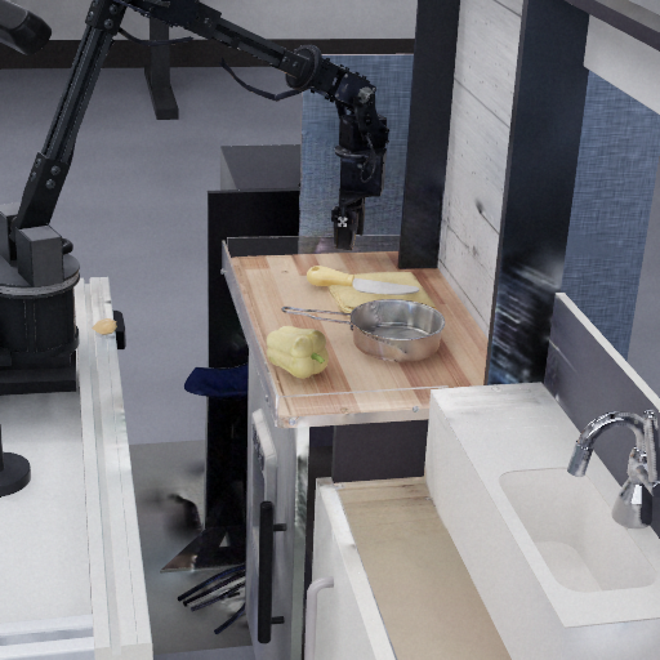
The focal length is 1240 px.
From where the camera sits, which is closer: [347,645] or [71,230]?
[347,645]

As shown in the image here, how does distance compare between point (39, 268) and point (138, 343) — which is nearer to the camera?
point (39, 268)

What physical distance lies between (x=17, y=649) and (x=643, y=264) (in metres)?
2.362

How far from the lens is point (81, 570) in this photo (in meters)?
1.010

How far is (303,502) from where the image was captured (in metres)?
1.230

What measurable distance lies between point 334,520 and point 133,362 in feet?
4.334

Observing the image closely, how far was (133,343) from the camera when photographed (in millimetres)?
2492

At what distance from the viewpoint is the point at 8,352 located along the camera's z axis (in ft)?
3.931

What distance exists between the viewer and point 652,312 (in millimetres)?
2729

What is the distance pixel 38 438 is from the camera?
1194mm

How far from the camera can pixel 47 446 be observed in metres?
1.182

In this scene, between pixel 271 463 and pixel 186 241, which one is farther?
pixel 186 241

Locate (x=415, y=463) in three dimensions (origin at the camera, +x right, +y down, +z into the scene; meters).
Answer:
(0.084, 0.131, 1.225)

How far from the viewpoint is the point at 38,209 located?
46.50 inches

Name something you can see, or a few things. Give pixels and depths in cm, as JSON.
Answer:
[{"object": "silver metal pot", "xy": [395, 320], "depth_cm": 135.9}, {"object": "knife", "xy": [369, 286], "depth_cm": 142.6}, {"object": "yellow bell pepper", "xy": [290, 352], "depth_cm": 122.3}, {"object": "dark blue cloth", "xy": [200, 383], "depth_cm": 177.9}]

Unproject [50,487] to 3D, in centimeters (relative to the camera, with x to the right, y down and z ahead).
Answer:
(-25.1, 14.2, 111.8)

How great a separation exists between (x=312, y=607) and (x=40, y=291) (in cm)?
39.2

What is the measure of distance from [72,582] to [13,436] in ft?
0.804
